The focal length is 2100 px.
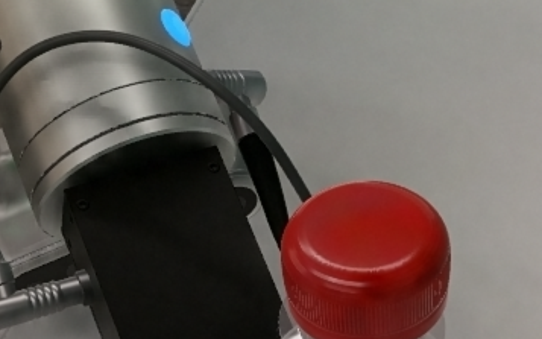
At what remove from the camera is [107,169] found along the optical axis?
0.54 m

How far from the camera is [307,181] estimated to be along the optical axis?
73.8cm

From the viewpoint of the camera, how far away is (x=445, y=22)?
800 millimetres

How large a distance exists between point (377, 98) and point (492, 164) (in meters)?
0.05

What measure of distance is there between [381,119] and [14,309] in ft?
0.83

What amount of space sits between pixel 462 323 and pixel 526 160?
0.269 feet

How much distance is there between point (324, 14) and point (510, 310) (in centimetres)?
16.4

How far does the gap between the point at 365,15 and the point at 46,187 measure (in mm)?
284

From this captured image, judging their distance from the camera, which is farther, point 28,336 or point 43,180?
point 28,336

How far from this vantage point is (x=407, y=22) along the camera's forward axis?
0.80 metres

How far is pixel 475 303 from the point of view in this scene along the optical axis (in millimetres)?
696

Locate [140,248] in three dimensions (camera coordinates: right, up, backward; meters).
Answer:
(-0.034, -0.020, -0.539)

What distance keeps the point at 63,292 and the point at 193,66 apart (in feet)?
0.23

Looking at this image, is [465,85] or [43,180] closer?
[43,180]

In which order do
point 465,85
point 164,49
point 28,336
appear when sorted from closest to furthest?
point 164,49 → point 28,336 → point 465,85

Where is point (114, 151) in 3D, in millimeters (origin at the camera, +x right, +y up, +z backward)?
(-40, 5, -536)

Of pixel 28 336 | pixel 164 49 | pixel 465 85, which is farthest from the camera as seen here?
pixel 465 85

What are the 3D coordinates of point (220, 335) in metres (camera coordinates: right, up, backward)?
(-0.013, -0.042, -0.530)

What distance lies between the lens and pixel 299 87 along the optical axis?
30.47 inches

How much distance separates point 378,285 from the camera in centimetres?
38.3

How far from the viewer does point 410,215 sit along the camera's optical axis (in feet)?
1.29

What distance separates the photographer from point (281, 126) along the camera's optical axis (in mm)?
759
